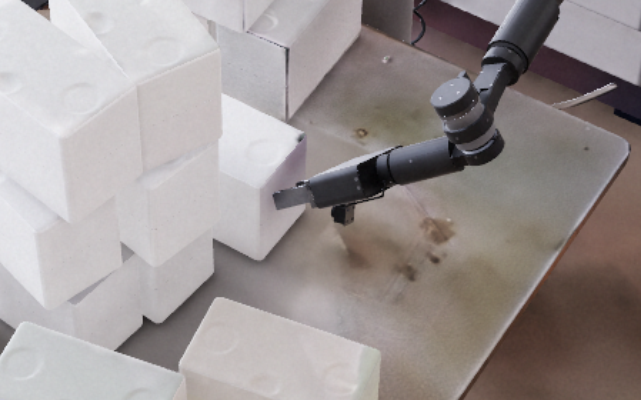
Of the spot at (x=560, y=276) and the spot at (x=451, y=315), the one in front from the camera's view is the spot at (x=451, y=315).
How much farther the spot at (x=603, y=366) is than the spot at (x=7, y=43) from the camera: 1.26 metres.
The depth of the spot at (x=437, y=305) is 2.63 metres.
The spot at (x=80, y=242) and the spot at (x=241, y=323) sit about 0.22 metres from each other.
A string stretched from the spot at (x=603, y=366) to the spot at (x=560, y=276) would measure 0.22 metres.
